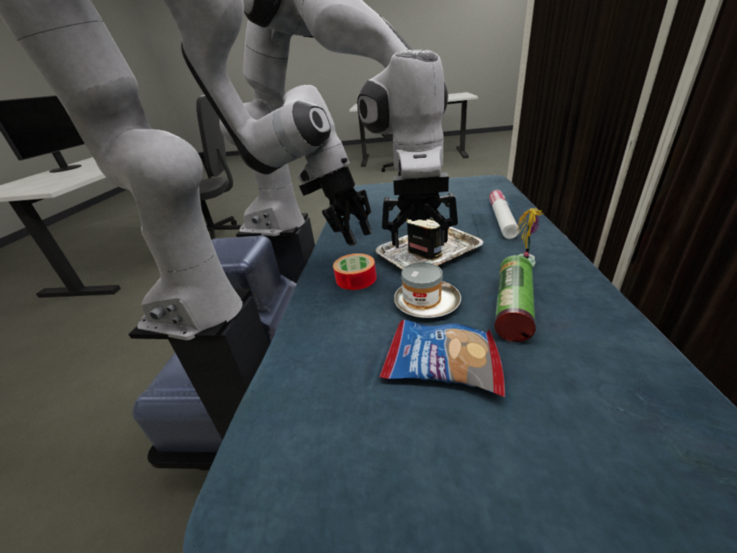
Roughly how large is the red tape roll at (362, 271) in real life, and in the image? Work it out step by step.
Real size ≈ 9.8 cm
Edges: (334, 274), (375, 268)
Size in pixels = √((375 − 334)² + (274 − 268)²) = 41 px
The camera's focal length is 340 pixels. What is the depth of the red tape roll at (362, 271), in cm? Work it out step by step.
Distance = focal length × real size ÷ size in pixels = 340 × 9.8 ÷ 41 = 81.3 cm
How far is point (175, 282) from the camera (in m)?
0.669
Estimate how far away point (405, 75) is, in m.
0.515
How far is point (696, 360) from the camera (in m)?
0.898
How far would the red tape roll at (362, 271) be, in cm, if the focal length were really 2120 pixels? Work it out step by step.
Distance = focal length × real size ÷ size in pixels = 2120 × 9.8 ÷ 41 = 506.7 cm
